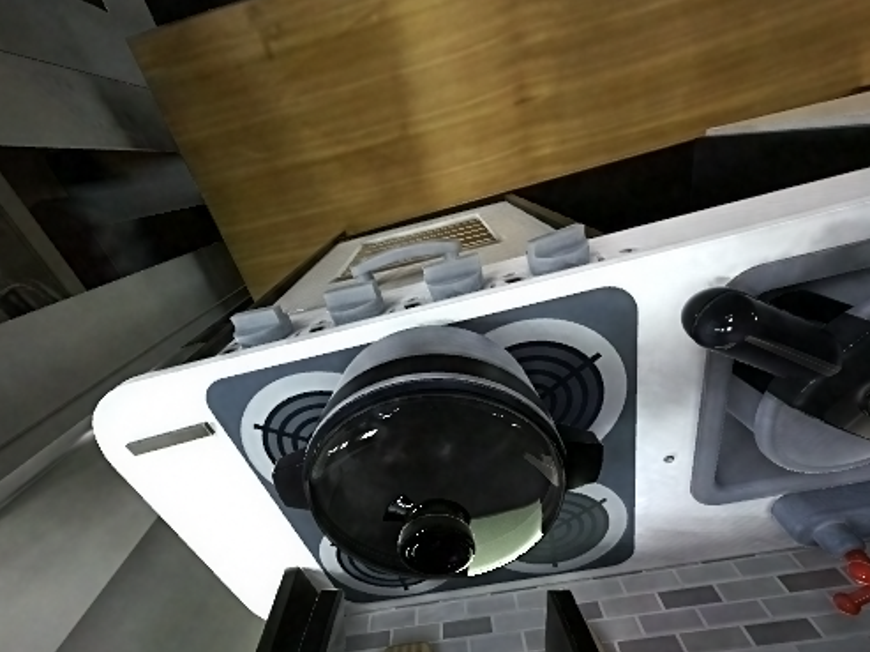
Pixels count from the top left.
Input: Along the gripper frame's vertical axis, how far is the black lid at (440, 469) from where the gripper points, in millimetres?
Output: The gripper should go 30 mm up.
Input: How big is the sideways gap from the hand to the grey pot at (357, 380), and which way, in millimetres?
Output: From here, 36 mm to the left.
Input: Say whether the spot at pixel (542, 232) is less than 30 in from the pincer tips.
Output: yep
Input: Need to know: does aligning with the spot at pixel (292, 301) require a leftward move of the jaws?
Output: yep
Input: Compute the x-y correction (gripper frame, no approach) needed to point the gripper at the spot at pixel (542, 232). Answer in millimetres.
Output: It's 107 mm to the right and 158 mm up in the gripper's frame.
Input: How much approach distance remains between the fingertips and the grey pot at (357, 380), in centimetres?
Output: About 4.8 cm, forward only.
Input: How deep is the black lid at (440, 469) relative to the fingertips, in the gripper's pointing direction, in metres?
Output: 0.028 m ahead.
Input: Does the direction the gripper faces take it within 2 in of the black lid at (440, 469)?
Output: yep
